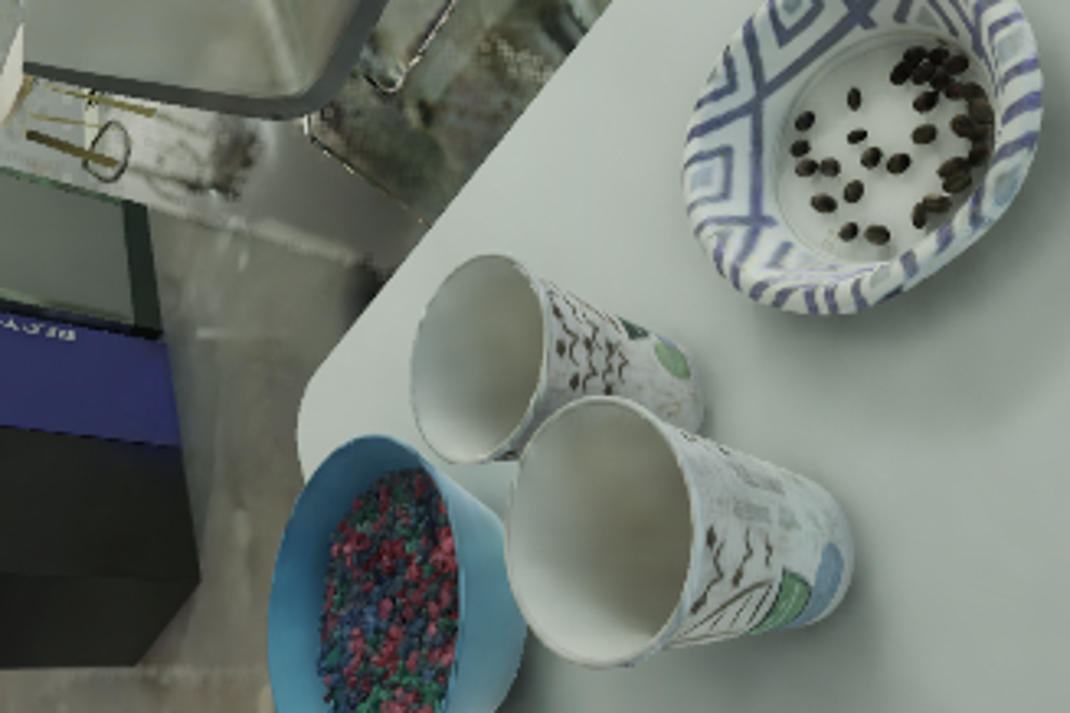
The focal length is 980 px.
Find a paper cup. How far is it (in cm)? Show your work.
Location: (600, 541)
Endpoints: (508, 490), (810, 624)
Span in pixels = sqrt((810 - 508)^2 + (624 - 490)^2) = 330 px
Real span ≈ 12.2 cm
Depth = focal length * real span / span in pixels = 980 * 12.2 / 330 = 36.2 cm
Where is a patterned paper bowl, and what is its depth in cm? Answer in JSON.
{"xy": [741, 240], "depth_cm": 42.0}
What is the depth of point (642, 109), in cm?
52.5
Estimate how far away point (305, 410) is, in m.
0.718
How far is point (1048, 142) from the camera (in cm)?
35.8
